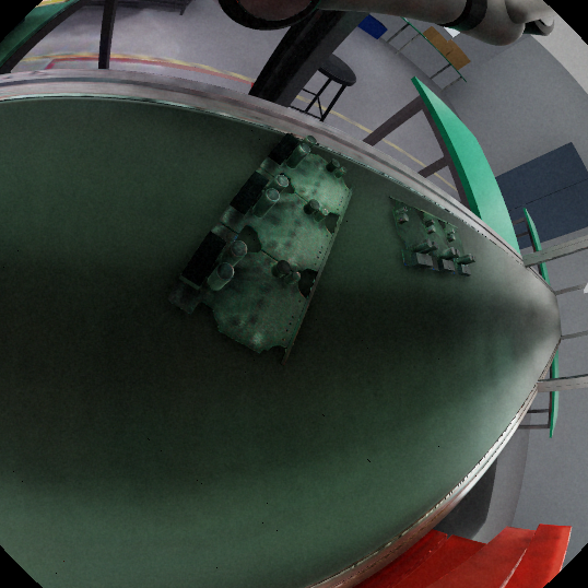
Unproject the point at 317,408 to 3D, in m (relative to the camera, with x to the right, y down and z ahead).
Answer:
(0.016, 0.079, 0.173)

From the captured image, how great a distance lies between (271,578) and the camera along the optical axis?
119mm

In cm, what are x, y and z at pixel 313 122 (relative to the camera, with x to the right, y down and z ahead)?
(2.0, -17.8, 23.8)

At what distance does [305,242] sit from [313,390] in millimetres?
106

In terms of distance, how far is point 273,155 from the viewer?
190mm

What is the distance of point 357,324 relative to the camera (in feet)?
0.680

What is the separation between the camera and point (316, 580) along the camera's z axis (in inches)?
5.24

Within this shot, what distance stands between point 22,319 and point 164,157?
13.8 cm

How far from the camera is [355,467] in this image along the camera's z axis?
0.584ft

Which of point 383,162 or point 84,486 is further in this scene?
point 383,162

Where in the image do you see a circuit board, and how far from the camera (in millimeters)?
(255, 310), 161 millimeters

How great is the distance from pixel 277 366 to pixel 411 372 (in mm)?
144

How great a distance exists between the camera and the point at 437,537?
0.849 ft

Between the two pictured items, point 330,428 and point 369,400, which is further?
point 369,400

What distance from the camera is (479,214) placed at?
520 millimetres

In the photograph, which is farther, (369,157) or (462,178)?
(462,178)

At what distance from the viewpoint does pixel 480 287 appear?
1.225 feet

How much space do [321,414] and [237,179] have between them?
179mm
